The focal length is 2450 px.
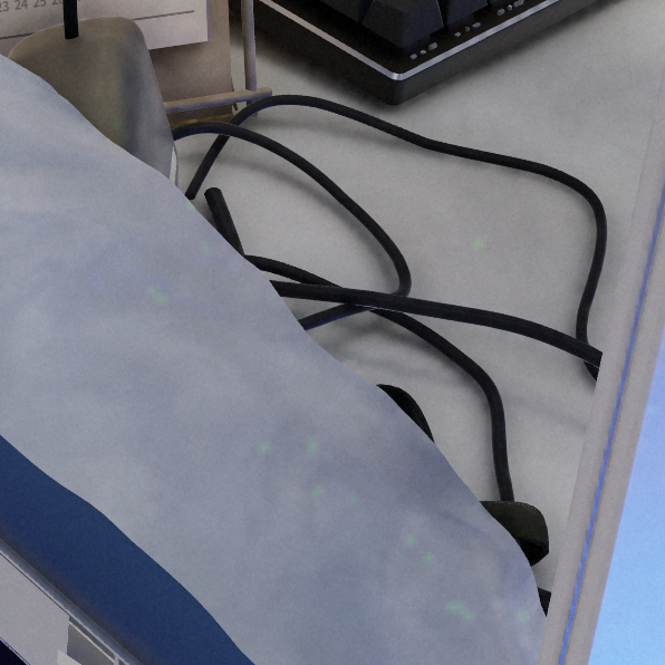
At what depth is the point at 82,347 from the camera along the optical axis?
0.597m

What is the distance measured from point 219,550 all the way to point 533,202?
24.9 cm

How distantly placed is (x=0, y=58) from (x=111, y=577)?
179mm

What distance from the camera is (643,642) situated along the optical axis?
40.2 centimetres

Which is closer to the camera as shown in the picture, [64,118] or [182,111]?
[64,118]

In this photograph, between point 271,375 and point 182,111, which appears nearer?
point 271,375

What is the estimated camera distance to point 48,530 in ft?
1.891

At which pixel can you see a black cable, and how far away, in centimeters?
[575, 182], 76.9 centimeters

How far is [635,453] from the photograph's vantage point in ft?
1.209

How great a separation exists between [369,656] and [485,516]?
2.78 inches

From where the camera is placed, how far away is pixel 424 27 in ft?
2.629

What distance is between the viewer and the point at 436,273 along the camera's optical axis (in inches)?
28.40

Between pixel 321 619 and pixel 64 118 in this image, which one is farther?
pixel 64 118

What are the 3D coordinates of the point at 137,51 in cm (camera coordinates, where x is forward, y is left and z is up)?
(71.1, 5.7, 8.1)

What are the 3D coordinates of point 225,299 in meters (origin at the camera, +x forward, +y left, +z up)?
(0.619, 0.027, 0.008)

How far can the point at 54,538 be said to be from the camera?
1.888ft

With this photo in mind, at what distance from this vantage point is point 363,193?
75.6cm

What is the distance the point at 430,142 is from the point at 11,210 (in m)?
0.196
